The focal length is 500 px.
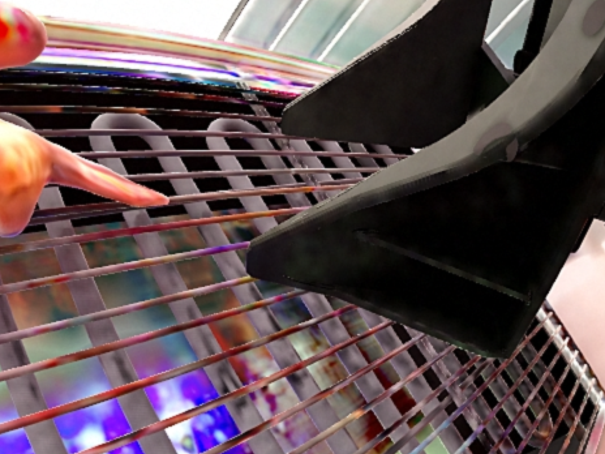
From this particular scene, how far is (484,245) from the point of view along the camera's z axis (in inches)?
4.99

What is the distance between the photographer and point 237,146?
453 mm

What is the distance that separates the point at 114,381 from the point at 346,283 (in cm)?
11.0

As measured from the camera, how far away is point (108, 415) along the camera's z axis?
321mm

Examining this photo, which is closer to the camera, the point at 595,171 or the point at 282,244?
the point at 595,171

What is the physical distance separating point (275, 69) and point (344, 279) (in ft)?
1.09

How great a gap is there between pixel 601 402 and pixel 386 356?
1.052ft

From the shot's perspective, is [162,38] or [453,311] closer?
[453,311]

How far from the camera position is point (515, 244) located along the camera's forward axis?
4.93 inches

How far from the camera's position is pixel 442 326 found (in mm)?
134

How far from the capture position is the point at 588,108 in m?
0.09

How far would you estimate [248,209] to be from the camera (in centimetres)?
31.8

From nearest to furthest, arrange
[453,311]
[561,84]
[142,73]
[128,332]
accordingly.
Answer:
1. [561,84]
2. [453,311]
3. [142,73]
4. [128,332]

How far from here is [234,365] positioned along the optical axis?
1.366 ft

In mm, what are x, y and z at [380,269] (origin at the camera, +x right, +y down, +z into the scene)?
(21, 12, 136)

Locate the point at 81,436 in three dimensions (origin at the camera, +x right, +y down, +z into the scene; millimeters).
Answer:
(-152, 142, 298)

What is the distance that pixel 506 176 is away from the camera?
0.371ft

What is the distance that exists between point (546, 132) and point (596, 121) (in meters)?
0.01

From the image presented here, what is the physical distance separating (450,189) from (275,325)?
15.8cm

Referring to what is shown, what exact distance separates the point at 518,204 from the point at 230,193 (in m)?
0.18

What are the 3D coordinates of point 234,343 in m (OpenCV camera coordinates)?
(-0.061, 0.103, 0.432)

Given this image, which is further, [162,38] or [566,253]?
[162,38]

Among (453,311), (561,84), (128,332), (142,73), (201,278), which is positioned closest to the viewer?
(561,84)
